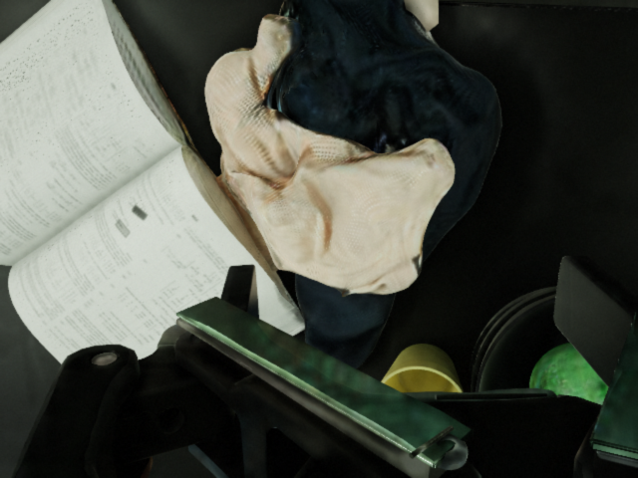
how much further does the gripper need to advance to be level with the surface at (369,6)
Around 337 mm.
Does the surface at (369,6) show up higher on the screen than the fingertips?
Yes.
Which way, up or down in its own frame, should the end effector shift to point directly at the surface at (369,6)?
Up.
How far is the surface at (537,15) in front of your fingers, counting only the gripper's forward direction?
Around 340 mm.
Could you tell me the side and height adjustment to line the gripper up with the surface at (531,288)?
175 mm right, 154 mm down.
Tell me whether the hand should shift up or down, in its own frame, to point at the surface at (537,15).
Up.
